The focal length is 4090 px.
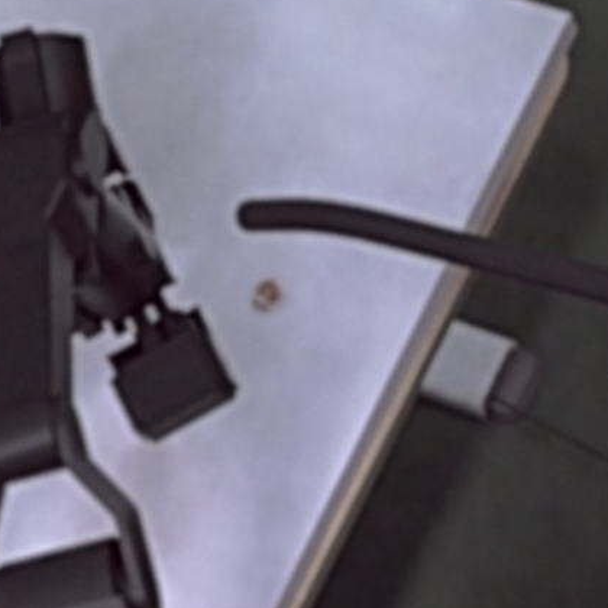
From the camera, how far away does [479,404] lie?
303.3 cm

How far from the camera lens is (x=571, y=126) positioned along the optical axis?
3.130 metres

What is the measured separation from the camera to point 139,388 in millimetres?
2244

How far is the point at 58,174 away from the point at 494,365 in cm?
99.6

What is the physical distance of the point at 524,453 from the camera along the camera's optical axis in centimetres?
302.9

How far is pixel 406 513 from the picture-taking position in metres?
3.038

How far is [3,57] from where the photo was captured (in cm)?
218.8

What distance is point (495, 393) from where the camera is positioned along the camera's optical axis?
119.36 inches

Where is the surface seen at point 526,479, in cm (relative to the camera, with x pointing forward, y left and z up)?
(302.0, -16.4, -13.0)

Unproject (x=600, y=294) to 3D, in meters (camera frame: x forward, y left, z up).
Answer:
(1.502, -0.109, 0.003)

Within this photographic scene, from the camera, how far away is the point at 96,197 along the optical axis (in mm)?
2140

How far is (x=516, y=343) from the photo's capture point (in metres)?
3.055

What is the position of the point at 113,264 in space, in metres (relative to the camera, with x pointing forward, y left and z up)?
(2.201, 0.102, 0.021)
